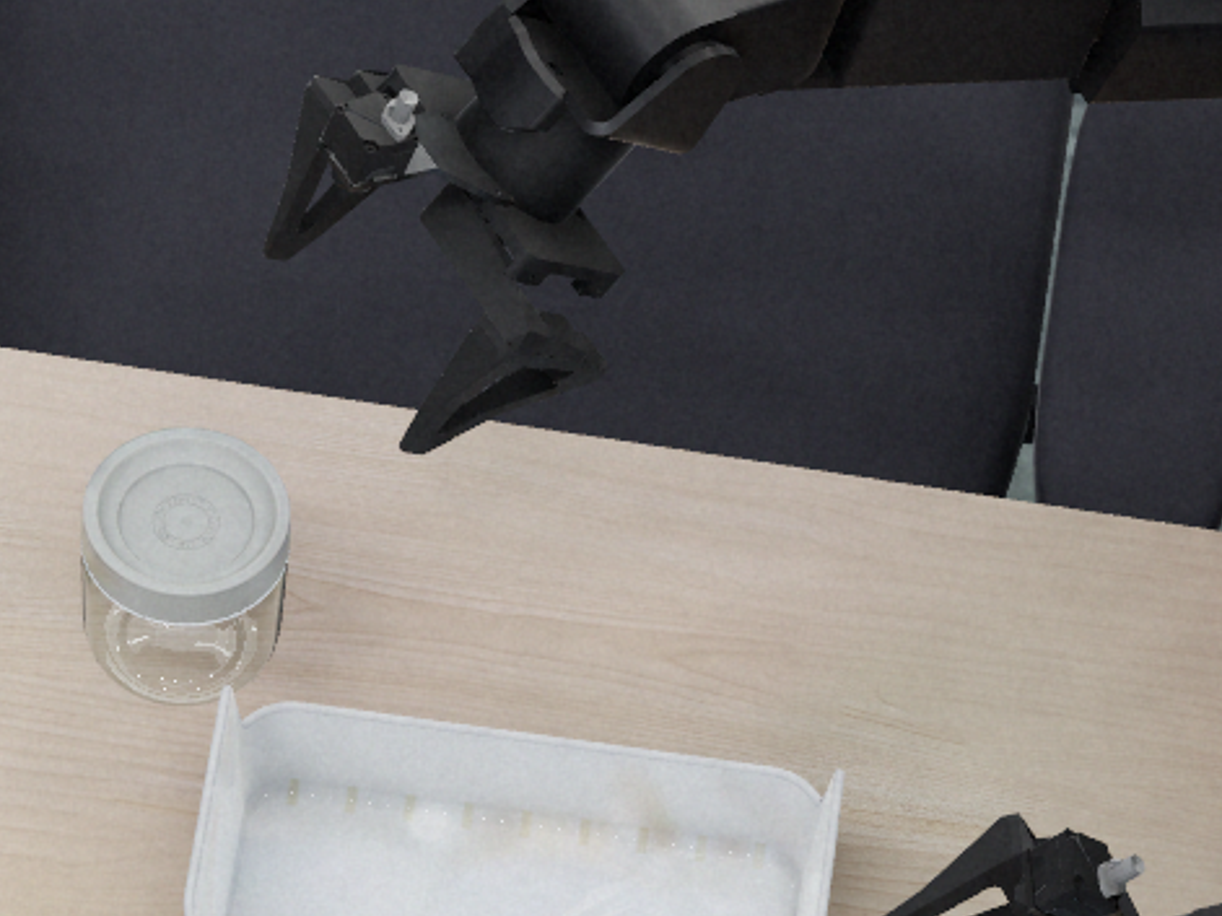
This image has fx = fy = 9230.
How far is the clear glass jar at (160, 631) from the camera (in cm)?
353.9
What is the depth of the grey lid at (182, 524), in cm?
347.2
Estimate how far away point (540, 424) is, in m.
3.83
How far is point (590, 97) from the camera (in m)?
3.44
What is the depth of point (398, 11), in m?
3.96
